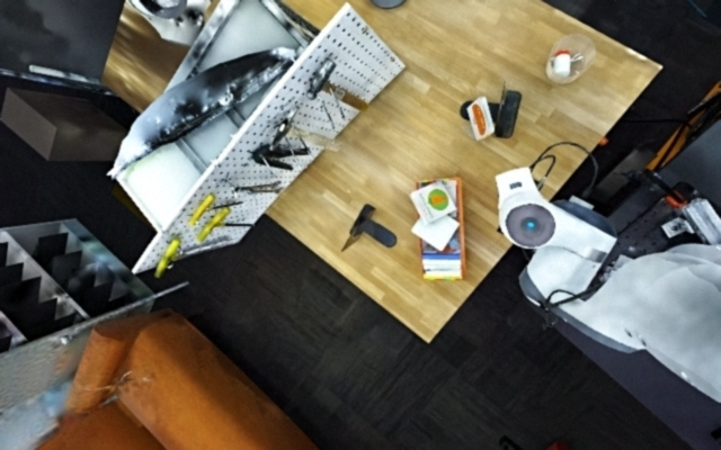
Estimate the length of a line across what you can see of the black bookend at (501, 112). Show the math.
Real span ≈ 12.0 cm
Endpoints: (495, 135), (507, 90)
Span in the image = sqrt((507 - 495)^2 + (135 - 90)^2) = 47 px
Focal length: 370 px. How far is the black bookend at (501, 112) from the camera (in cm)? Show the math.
Distance = focal length * real span / span in the image = 370 * 12.0 / 47 = 94.5 cm
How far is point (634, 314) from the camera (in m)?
0.375
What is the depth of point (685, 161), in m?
0.830
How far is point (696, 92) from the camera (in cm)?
137.5
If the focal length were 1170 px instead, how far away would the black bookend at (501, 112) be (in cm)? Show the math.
Distance = focal length * real span / span in the image = 1170 * 12.0 / 47 = 298.7 cm
